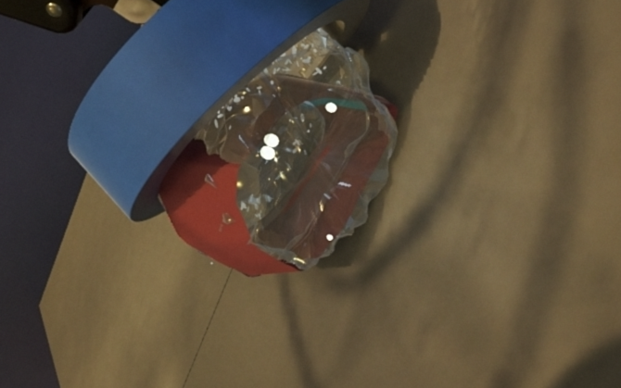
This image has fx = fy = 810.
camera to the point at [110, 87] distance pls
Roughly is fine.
about 0.19 m
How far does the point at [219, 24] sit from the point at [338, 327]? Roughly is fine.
about 0.09 m
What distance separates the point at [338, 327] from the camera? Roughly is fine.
about 0.23 m
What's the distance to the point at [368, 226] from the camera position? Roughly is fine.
about 0.23 m
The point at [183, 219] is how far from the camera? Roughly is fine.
about 0.23 m
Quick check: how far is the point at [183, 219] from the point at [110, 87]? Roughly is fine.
about 0.05 m
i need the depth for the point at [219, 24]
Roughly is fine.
about 0.19 m
